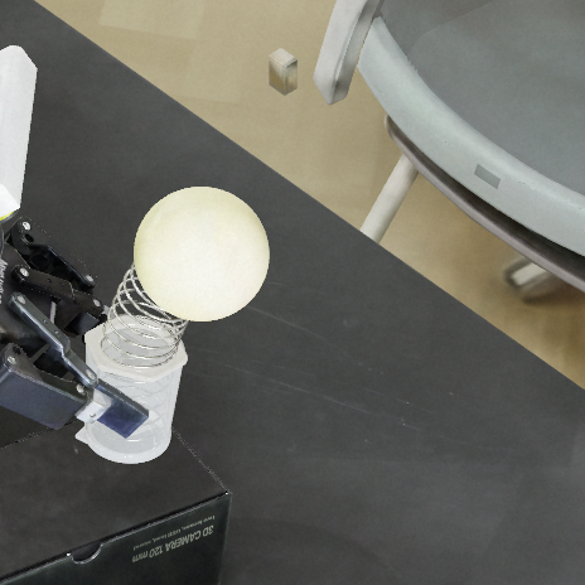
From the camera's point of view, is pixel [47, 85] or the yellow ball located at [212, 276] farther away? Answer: pixel [47, 85]
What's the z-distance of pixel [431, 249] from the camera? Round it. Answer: approx. 323 centimetres
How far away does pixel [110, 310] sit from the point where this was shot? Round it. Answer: approx. 162 centimetres
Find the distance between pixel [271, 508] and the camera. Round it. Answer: approx. 179 centimetres
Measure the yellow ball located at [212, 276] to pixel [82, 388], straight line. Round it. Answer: approx. 10 centimetres
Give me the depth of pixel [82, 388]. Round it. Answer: approx. 159 centimetres
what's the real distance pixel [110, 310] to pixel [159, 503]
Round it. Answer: approx. 13 centimetres
